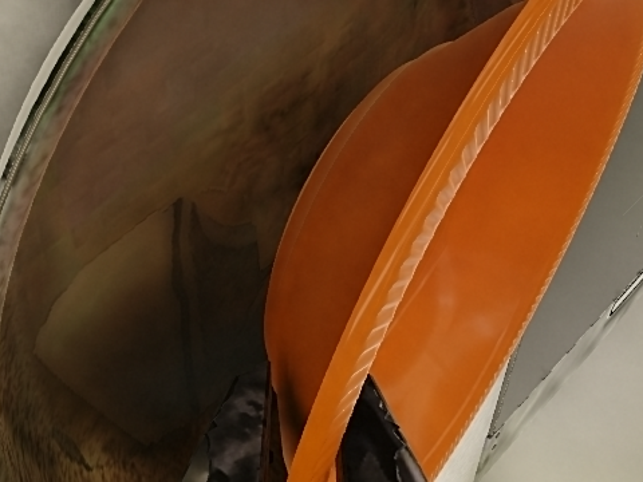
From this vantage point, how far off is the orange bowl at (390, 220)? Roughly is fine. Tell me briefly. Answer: I'd say 11 centimeters.
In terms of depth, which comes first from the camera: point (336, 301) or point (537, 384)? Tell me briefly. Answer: It's point (336, 301).
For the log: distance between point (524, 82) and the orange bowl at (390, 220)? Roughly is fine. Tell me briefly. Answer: Close to 10 centimeters.
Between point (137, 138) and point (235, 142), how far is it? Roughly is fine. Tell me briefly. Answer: Somewhere around 3 centimeters.
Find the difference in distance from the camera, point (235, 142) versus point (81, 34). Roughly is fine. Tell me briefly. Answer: Depth difference is 8 centimeters.
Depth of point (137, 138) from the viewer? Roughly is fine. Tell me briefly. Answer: The camera is 15 centimeters from point (137, 138).
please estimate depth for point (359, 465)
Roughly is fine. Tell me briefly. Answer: Looks like 11 centimeters.
